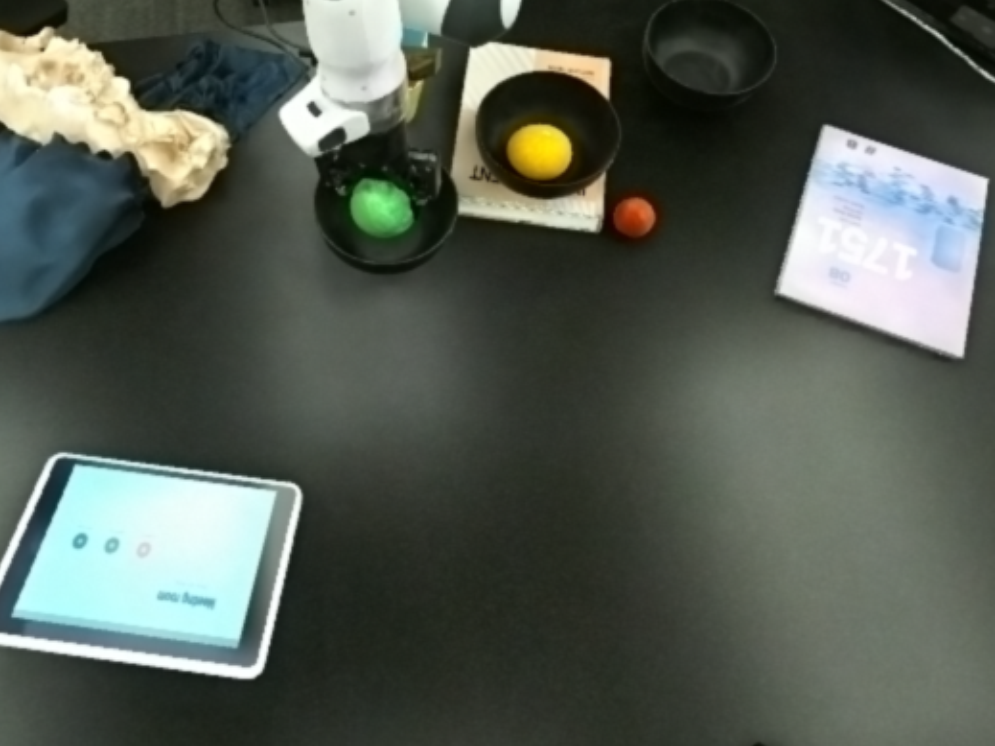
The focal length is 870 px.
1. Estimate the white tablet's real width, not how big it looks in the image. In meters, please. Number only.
0.265
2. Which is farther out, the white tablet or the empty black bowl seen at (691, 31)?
empty black bowl
